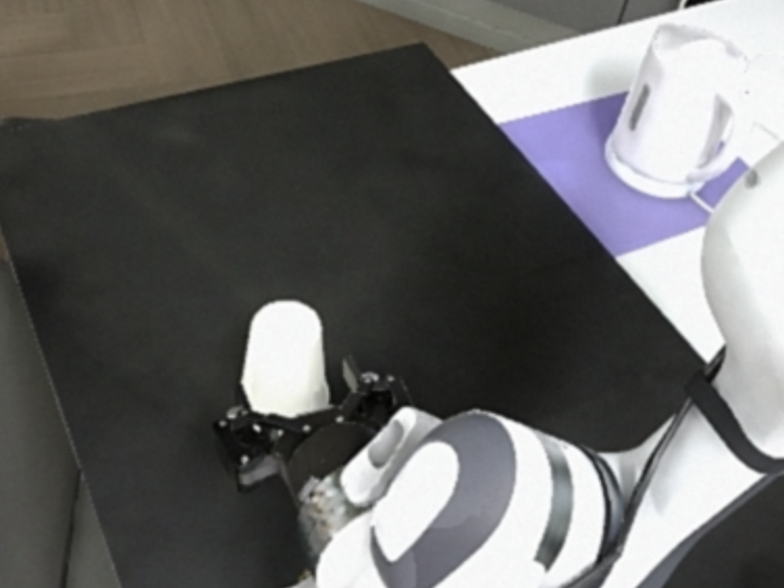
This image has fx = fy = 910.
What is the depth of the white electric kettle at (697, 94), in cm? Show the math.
Physical size ≈ 19.3 cm
Edges: (662, 182), (721, 35)
Apparent size = √((721 - 662)² + (182 - 35)²) = 158 px
Depth = focal length × physical size / apparent size = 910 × 19.3 / 158 = 111.2 cm
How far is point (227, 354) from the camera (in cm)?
88.5
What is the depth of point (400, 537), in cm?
49.5
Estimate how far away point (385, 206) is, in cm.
106.3
